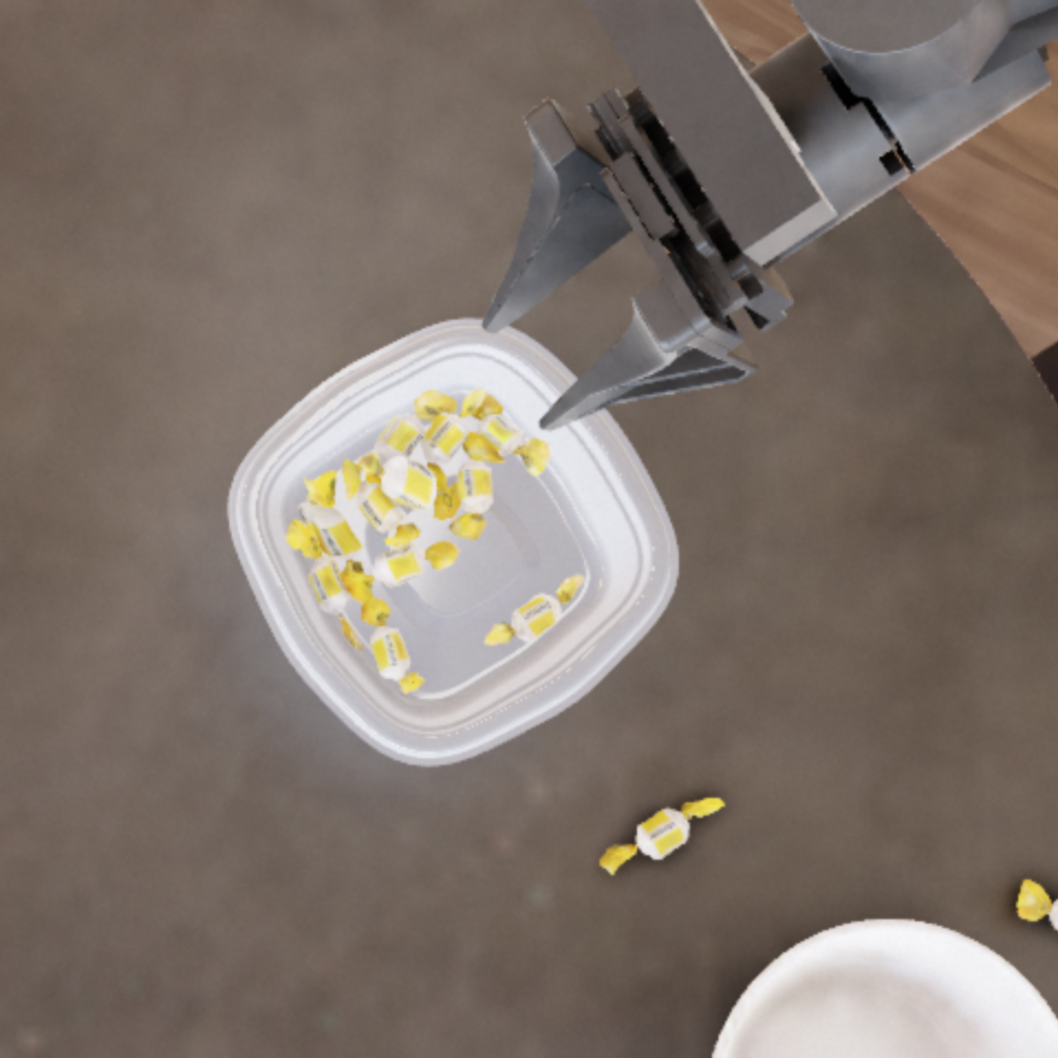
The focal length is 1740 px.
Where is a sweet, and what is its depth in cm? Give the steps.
Pixel: (666, 832)
Edges: (608, 871), (712, 797)
Size in the image = sqrt((712 - 608)**2 + (871 - 797)**2) = 128 px
Real size ~ 5.8 cm
Depth = focal length * real size / size in the image = 1740 * 5.8 / 128 = 78.8 cm
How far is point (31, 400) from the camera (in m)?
0.822
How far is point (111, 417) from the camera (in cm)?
82.3
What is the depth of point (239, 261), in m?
0.843
